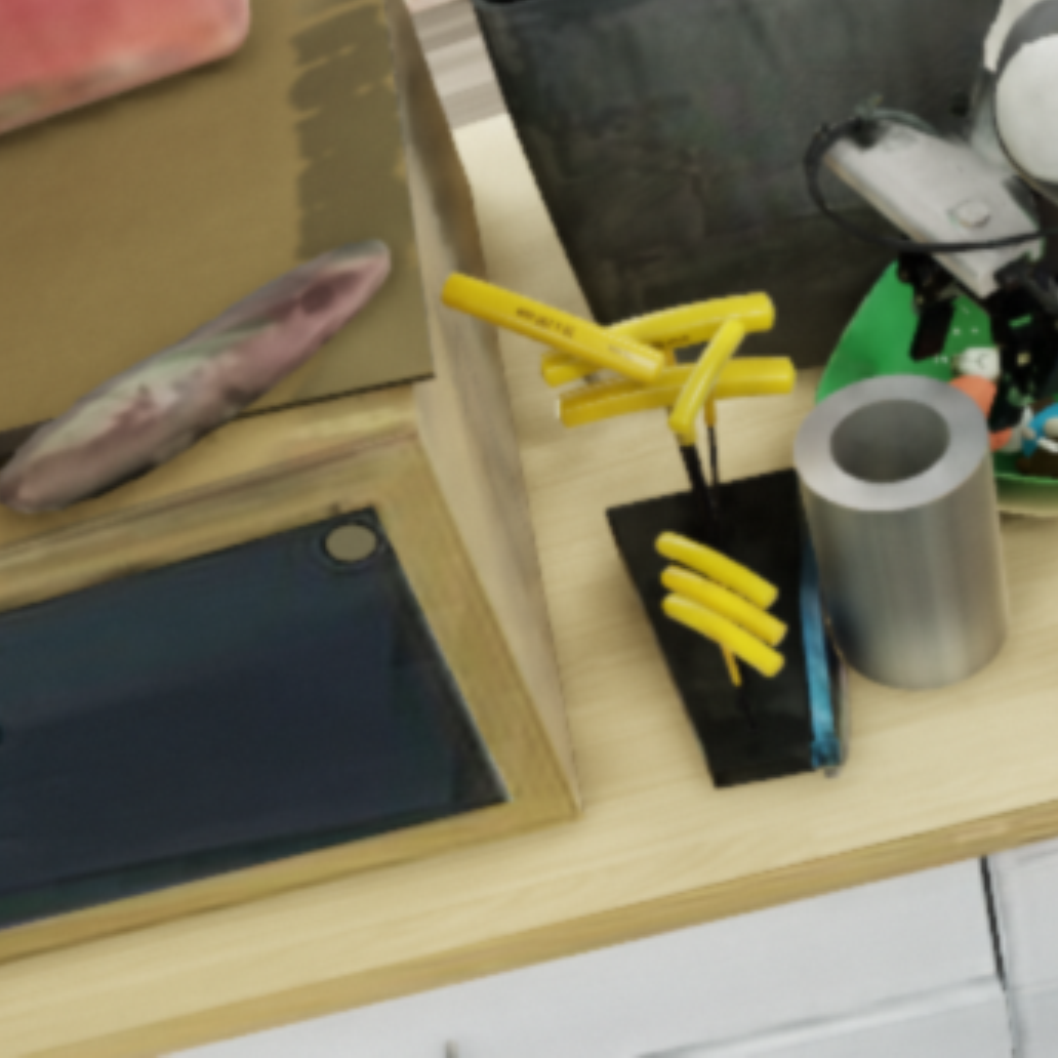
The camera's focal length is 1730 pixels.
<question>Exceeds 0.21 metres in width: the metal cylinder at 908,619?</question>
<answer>no</answer>
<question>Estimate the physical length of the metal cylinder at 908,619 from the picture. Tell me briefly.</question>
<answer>I'd guess 0.184 metres.</answer>
